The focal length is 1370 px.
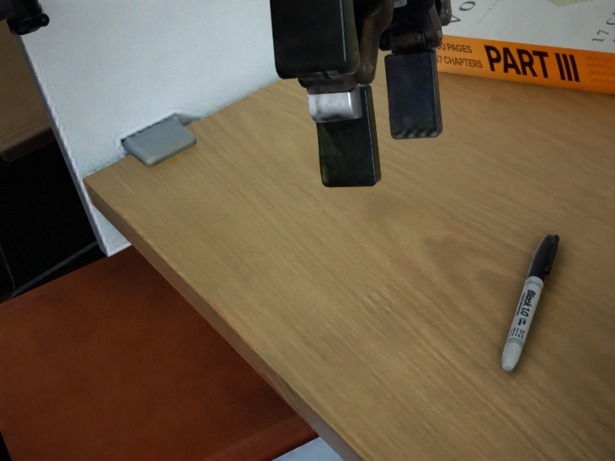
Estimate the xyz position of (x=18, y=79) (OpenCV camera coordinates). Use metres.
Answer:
(-0.313, -0.163, 1.477)

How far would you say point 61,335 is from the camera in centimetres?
148.1

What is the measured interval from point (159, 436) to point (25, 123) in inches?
13.68

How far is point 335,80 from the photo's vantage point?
48.7cm

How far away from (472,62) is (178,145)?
0.887ft

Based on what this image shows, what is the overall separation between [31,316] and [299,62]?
1.103 m

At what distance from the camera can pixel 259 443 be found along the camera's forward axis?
1.279 meters

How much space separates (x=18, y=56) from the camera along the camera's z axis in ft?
5.009

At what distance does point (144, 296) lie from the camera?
1503mm

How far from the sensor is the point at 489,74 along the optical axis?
1190mm

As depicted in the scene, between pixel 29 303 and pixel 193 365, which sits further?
pixel 29 303

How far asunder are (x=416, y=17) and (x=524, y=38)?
0.601 meters

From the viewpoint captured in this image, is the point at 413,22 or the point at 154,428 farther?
the point at 154,428

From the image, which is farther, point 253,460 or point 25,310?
point 25,310

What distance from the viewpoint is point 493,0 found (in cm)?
121.5

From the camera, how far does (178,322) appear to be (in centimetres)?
144.8

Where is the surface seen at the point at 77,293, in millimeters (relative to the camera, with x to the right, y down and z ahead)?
(-259, 71, 1540)
